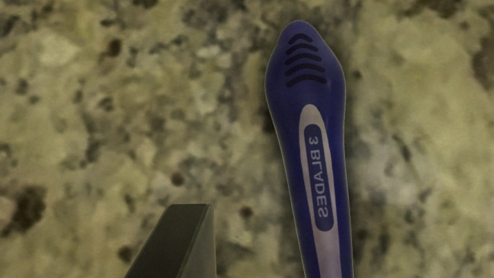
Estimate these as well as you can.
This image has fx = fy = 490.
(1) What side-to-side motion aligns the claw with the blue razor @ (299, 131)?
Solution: Left: 1.2 cm.
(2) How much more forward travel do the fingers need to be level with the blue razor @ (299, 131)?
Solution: 4.3 cm.
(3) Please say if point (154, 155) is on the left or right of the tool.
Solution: Left.
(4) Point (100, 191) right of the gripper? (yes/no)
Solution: No.
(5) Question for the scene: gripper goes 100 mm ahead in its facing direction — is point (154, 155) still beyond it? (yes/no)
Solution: No.
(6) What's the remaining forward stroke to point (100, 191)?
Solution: 5.3 cm.
